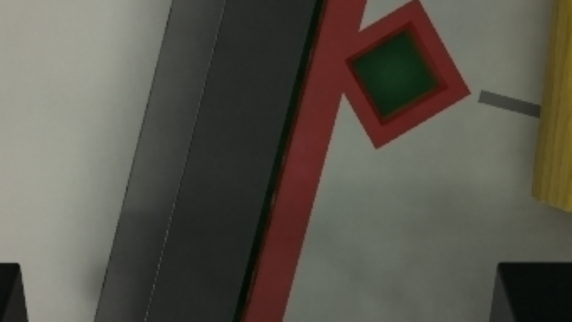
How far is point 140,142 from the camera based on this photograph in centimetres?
15.9

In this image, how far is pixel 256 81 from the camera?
0.452 ft

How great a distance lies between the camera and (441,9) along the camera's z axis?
0.138m

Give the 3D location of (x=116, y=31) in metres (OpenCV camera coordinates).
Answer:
(-0.028, -0.022, 0.182)

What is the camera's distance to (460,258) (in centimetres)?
14.1

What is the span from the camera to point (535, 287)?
4.01 inches

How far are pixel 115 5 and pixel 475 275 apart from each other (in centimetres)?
7.8

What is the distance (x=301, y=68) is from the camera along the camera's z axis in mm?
144

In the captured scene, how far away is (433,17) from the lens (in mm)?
138

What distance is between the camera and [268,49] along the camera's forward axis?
13.8 cm

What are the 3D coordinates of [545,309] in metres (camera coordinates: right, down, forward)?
(0.024, 0.014, 0.099)

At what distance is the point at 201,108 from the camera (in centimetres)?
13.8

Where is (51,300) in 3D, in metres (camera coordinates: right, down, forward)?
(-0.040, 0.024, 0.185)
